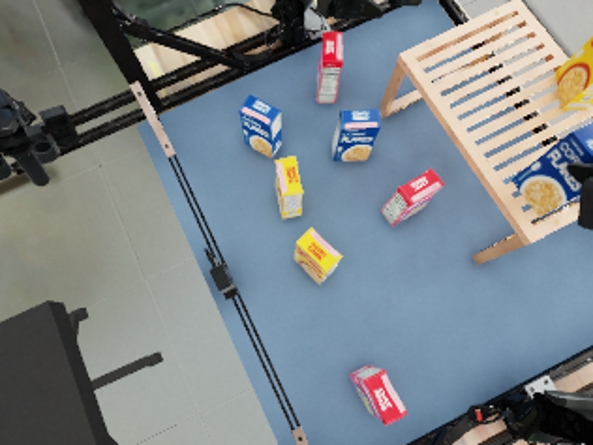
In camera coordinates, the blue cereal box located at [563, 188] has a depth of 53.8cm.
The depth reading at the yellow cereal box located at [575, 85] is 65.9cm.
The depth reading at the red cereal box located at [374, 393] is 56.2cm.
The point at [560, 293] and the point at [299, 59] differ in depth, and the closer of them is the point at [560, 293].
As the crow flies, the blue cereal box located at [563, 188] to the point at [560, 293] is 32.6cm.
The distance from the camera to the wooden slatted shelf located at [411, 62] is 71.0cm.
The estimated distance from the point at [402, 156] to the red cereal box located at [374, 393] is 50.5cm.
